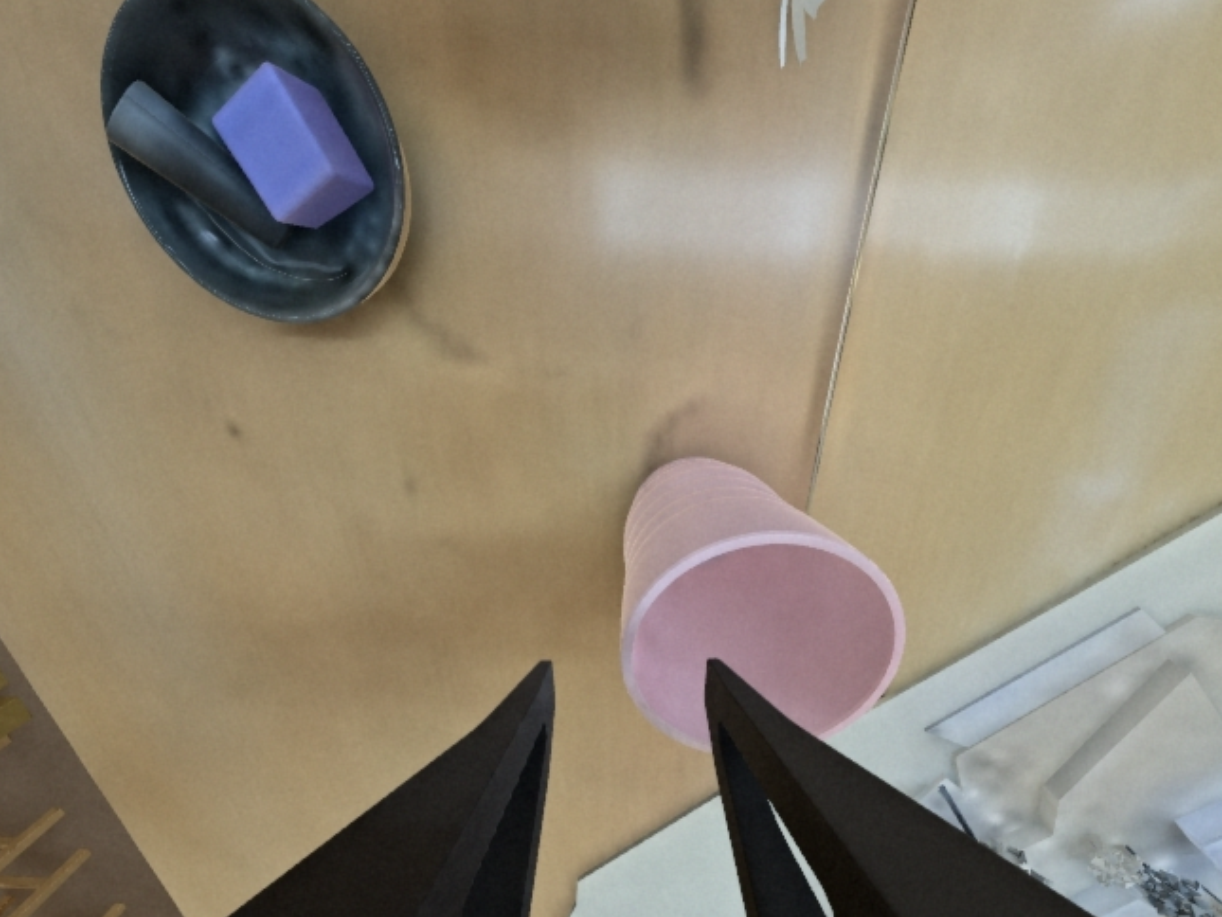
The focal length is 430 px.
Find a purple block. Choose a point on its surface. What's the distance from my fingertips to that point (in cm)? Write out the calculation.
Where the fingertips would meet: pixel (629, 680), depth ≈ 11.2 cm
Purple block: pixel (305, 150), depth ≈ 13.2 cm
Ahead = object depth - fingertip depth = 13.2 - 11.2 = 2.0 cm
Right of the fingertips ≈ -9.8 cm
Down from the fingertips ≈ -15.4 cm
Total distance = sqrt(ahead^2 + right^2 + down^2) = sqrt(2.0^2 + (-9.8)^2 + (-15.4)^2) = 18.4 cm
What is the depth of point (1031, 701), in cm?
25.0
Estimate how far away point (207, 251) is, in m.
0.153
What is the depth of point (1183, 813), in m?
0.268
